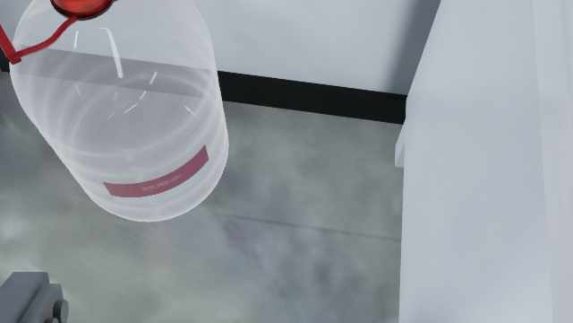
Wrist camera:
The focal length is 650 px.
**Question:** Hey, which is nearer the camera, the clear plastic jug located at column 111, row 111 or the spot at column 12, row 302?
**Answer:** The spot at column 12, row 302

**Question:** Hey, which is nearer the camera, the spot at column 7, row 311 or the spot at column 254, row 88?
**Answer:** The spot at column 7, row 311

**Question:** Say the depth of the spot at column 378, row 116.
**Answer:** 120.5 centimeters

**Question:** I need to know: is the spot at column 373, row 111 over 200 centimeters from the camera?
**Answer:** No

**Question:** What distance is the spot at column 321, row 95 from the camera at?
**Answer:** 116.7 centimeters

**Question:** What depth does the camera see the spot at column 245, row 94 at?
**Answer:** 120.5 centimeters

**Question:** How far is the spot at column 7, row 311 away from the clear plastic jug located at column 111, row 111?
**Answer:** 74.0 centimeters

